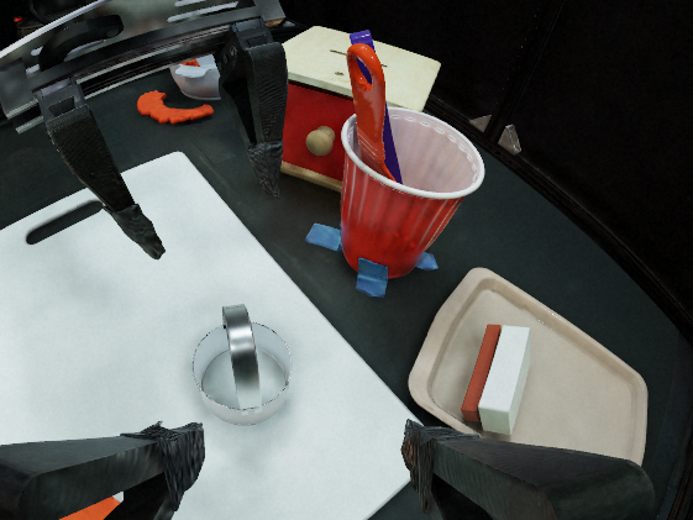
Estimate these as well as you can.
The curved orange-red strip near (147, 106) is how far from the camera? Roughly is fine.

41 centimetres

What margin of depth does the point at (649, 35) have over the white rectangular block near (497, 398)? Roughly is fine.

6 centimetres

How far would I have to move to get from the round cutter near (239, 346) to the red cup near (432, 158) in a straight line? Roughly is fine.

21 centimetres

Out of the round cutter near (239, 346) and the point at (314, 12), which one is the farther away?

the point at (314, 12)

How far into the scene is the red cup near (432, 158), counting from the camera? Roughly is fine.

30 centimetres

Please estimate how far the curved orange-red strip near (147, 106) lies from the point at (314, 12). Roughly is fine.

40 centimetres

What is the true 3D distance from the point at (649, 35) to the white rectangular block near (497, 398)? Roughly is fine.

40 centimetres

